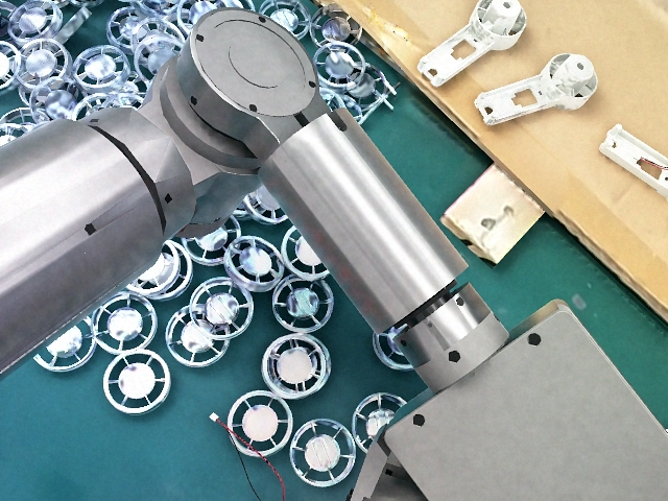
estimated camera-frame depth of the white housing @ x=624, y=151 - 52.4 centimetres.
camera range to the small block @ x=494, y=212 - 51.0 centimetres.
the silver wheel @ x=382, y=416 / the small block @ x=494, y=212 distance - 16.1 centimetres.
